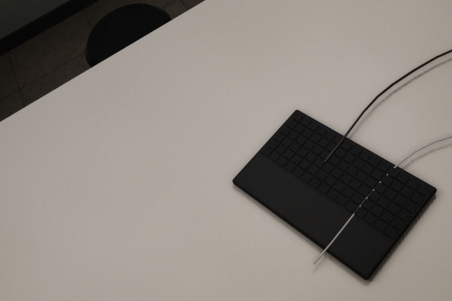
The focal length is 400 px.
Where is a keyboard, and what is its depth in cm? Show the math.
Position in the image: (340, 190)
Edges: (269, 138), (402, 235)
Apparent size = sqrt((402 - 269)^2 + (235 - 138)^2) = 165 px
True size: about 29.6 cm
Distance from the camera = focal length * true size / apparent size = 400 * 29.6 / 165 = 71.8 cm
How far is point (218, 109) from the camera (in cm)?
87.1
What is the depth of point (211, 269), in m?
0.72
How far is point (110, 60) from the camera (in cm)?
101.2
